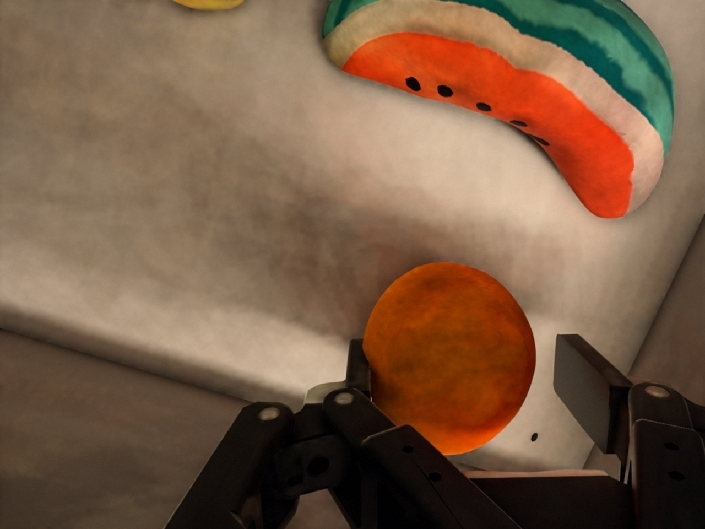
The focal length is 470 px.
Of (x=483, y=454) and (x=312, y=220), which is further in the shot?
(x=483, y=454)

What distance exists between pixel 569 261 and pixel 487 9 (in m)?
0.10

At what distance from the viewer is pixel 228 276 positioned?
192 millimetres

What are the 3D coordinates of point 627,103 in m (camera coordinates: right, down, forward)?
(0.086, -0.050, 0.147)

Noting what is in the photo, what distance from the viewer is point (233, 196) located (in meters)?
0.19

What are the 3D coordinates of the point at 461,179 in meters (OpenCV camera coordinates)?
(0.043, -0.033, 0.184)

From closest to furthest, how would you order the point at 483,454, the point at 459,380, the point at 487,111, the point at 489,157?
1. the point at 459,380
2. the point at 487,111
3. the point at 489,157
4. the point at 483,454

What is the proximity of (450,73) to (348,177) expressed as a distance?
2.19 inches

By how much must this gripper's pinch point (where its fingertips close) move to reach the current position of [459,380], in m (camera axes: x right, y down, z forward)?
(-0.009, -0.001, -0.044)

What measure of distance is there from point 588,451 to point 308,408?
0.492ft

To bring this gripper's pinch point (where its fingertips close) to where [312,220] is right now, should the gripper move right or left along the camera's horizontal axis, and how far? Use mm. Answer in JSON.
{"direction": "left", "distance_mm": 54}

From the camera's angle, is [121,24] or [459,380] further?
[121,24]

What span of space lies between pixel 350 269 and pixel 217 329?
6.1cm

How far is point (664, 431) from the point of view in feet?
0.31

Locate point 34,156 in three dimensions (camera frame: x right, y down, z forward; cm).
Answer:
(-12.4, -4.2, 18.3)

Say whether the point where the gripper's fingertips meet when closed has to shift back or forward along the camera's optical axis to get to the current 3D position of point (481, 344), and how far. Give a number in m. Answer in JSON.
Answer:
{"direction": "back", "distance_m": 0.043}

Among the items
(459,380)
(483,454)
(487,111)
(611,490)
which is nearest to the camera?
(611,490)

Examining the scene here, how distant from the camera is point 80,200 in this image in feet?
0.61

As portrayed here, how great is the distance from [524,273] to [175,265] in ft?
0.47

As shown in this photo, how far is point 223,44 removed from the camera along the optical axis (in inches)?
6.85

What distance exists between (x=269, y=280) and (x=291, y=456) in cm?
9.3

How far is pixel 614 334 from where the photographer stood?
19.7cm

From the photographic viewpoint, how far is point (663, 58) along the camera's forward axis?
0.495ft

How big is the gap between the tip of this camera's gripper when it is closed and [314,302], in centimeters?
6.2

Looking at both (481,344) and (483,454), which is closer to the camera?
(481,344)

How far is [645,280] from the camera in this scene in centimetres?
19.2

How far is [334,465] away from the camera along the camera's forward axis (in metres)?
0.11
